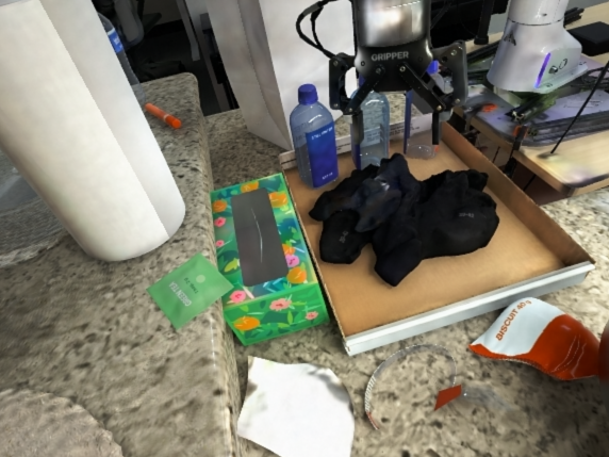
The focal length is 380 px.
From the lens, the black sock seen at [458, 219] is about 53.0 centimeters away.
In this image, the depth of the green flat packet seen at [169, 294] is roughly 42.3 centimeters.
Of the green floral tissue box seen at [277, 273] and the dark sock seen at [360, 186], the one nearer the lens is the green floral tissue box.
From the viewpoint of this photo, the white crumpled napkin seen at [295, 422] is 41.3 centimeters away.
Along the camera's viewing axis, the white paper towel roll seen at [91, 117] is 35.6 centimeters out.
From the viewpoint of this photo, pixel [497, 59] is 90.8 centimeters away.
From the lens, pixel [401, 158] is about 61.9 centimeters away.
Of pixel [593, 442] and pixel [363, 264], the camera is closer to pixel [593, 442].
